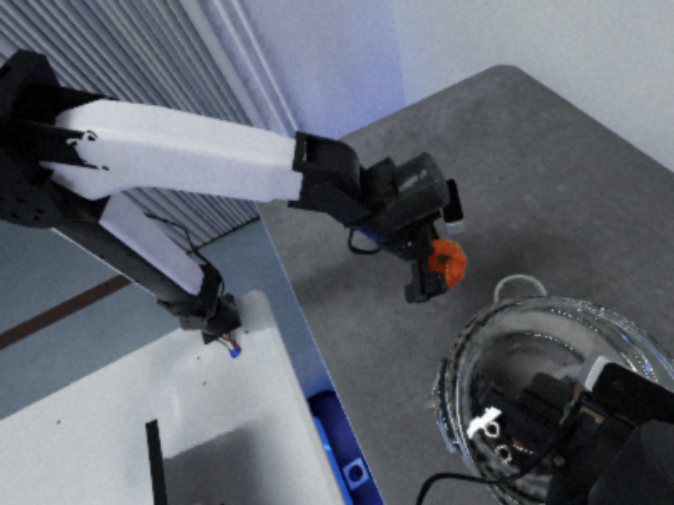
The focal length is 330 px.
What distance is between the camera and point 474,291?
546 millimetres

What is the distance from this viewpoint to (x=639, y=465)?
3.93 inches

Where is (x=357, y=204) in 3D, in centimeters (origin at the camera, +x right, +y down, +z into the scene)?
(2.8, -4.7, 32.6)

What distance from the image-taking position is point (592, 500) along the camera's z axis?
119 mm

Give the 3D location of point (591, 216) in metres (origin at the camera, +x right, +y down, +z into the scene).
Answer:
(0.496, -0.070, 0.542)

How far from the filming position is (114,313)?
180.9 centimetres

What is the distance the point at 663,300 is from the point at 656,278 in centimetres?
3.9

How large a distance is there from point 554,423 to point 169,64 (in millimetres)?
1410

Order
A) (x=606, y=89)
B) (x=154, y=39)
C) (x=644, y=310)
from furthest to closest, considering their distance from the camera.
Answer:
(x=154, y=39) > (x=606, y=89) > (x=644, y=310)

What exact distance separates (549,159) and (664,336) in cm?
40.2

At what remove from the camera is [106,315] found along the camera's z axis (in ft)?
5.97

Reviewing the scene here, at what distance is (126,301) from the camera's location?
182.6cm

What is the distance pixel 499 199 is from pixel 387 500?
1.821ft

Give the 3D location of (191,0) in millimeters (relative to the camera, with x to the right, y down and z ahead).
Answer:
(-401, -756, 1102)

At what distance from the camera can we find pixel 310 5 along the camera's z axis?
3.991 feet

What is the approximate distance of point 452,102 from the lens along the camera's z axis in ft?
2.64

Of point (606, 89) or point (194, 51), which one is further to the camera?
point (194, 51)

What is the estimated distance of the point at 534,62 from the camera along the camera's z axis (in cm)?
74.8

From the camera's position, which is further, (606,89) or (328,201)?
(606,89)

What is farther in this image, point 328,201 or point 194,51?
point 194,51

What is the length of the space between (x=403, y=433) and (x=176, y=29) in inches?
51.26

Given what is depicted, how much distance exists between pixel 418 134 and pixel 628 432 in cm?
75.1

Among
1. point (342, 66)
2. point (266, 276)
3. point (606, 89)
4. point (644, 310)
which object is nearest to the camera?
point (644, 310)
